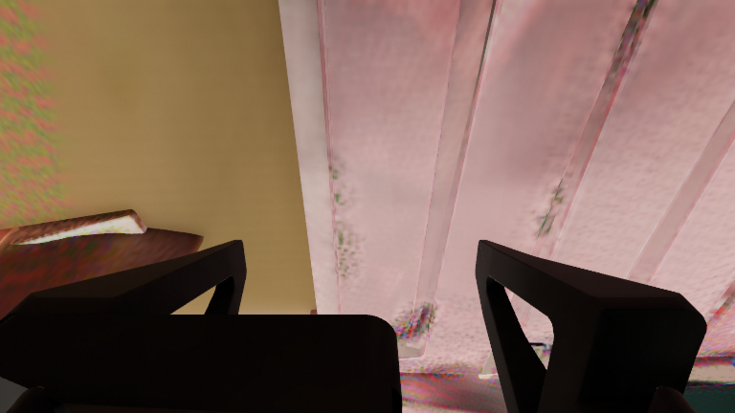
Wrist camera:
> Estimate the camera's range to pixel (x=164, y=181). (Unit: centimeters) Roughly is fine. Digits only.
22
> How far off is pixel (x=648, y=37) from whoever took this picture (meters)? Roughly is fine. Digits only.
0.13
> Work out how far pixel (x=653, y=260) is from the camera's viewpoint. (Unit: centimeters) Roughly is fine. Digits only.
21
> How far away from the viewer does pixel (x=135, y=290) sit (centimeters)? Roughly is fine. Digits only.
9
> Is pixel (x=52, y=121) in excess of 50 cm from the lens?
No.
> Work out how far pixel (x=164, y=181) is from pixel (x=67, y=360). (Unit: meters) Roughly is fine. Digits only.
0.16
